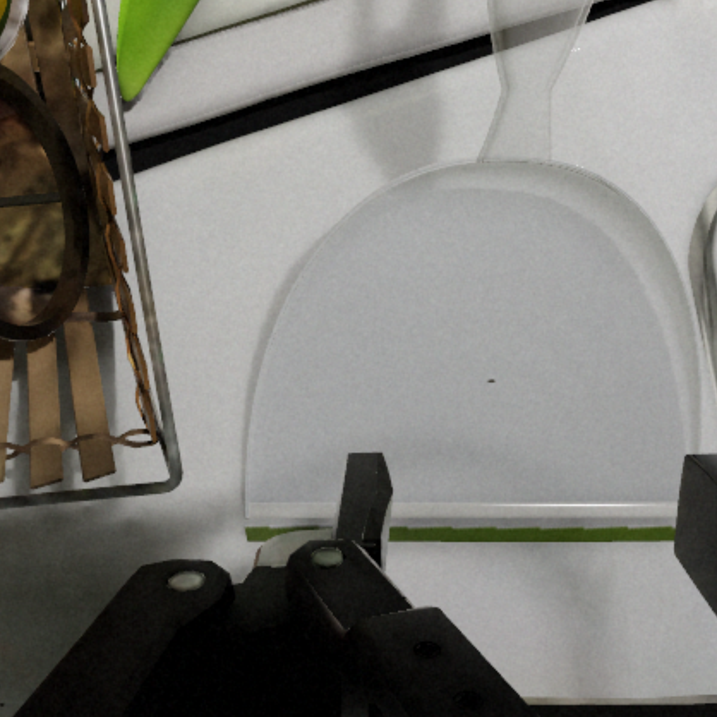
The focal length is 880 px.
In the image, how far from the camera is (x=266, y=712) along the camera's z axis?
0.383 feet

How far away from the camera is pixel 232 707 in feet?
0.376

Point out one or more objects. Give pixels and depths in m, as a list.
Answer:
- green plastic utensil (168, 2): 0.317 m
- dustpan (412, 347): 0.373 m

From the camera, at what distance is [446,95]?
347mm

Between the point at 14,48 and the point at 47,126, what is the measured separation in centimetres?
3.5

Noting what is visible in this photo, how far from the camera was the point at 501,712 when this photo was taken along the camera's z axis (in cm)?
8.2

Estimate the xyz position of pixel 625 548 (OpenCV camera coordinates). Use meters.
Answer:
(0.124, 0.088, 0.406)

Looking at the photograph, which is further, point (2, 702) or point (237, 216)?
point (2, 702)

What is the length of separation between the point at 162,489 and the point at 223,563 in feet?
0.481

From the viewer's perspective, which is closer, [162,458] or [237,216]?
[237,216]

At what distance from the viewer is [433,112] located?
0.349 meters

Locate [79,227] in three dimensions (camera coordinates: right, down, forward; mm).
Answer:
(-100, -47, 324)

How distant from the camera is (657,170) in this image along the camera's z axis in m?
0.359

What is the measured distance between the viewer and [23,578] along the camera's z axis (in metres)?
0.409

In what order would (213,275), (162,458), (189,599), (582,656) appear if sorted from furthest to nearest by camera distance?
(582,656)
(162,458)
(213,275)
(189,599)

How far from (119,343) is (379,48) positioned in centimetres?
15.9

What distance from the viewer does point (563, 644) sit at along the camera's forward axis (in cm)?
42.2

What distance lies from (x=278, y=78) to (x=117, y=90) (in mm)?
112
